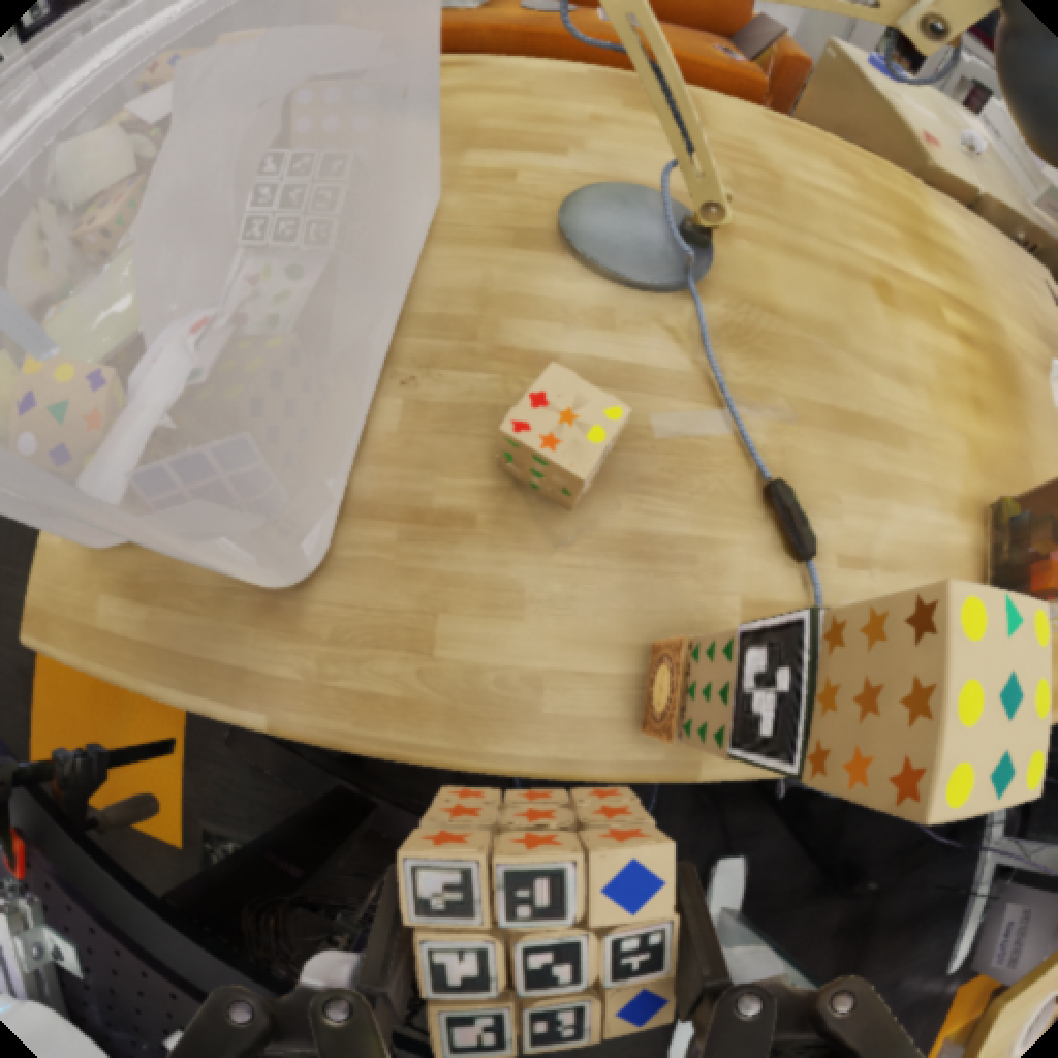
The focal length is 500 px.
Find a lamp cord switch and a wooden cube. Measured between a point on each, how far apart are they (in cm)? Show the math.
Lamp cord switch: at (790, 534), depth: about 30.6 cm
Wooden cube: at (548, 455), depth: about 26.6 cm
Gap in the image plane: about 17.2 cm
Depth gap = 30.6 - 26.6 = 4.0 cm
Straight-line distance = sqrt(gap in the image plane^2 + depth gap^2) = sqrt(17.2^2 + 4.0^2) = 17.7 cm
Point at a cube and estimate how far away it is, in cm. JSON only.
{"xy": [561, 968], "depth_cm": 7.3}
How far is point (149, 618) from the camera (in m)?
0.276
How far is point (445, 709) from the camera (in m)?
0.279
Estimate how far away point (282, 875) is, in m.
0.434
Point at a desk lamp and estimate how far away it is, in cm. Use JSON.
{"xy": [641, 236], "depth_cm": 37.7}
